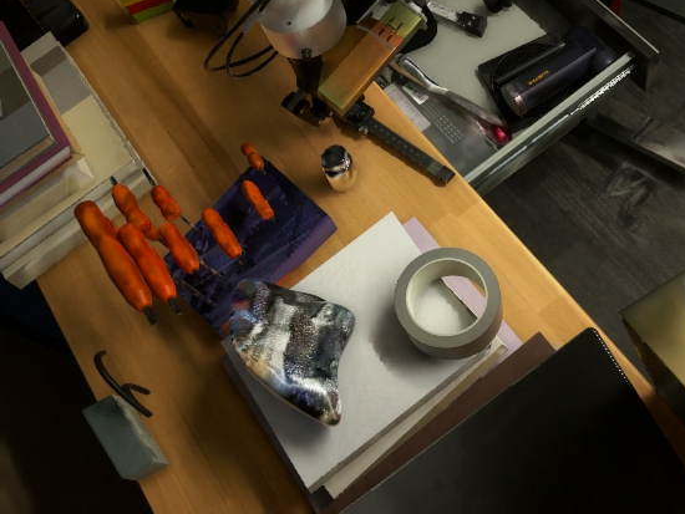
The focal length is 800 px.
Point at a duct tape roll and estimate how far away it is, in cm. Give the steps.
Location: (481, 274)
Endpoints: (424, 252), (475, 354)
Size in pixels = √((475 - 424)² + (354 - 252)²) = 114 px
Actual size ≈ 11.3 cm
Depth = focal length × actual size / size in pixels = 800 × 11.3 / 114 = 79.3 cm
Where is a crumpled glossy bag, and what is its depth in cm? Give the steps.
Location: (298, 337)
Endpoints: (230, 334), (338, 365)
Size in pixels = √((338 - 230)² + (365 - 334)²) = 112 px
Actual size ≈ 11.0 cm
Depth = focal length × actual size / size in pixels = 800 × 11.0 / 112 = 78.6 cm
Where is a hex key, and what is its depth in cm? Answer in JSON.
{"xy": [162, 194], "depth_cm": 84.1}
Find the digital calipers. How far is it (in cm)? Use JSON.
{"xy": [358, 110], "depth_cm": 101.5}
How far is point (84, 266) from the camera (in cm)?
103.1
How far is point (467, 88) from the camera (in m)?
1.198
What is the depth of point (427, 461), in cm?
66.0
